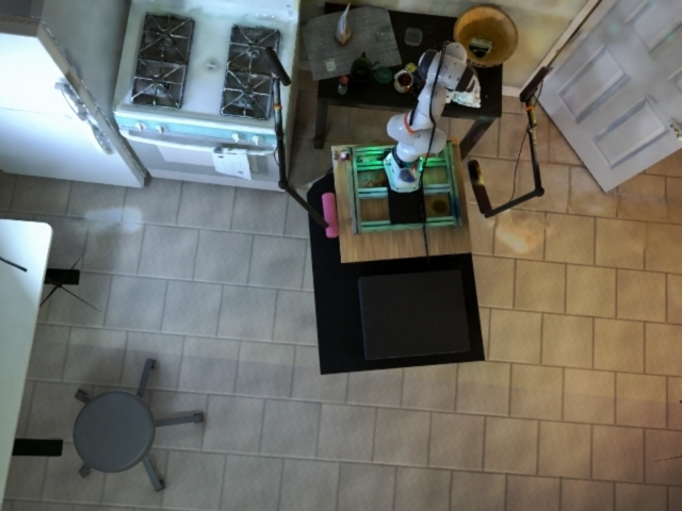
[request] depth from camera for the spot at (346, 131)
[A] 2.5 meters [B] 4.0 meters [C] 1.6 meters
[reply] B
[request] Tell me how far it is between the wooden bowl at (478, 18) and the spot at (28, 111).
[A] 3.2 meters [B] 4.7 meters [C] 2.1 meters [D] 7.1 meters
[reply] C
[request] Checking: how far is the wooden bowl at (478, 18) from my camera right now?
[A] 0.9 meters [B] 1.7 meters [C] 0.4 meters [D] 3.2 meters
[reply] D
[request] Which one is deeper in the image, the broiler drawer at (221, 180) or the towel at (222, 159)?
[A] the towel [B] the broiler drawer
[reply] B
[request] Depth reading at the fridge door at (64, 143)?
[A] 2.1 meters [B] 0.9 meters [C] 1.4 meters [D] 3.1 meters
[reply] D
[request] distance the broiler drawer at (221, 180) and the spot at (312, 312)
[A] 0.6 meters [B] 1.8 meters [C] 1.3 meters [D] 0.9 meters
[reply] D
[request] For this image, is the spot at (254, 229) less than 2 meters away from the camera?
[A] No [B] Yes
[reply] A
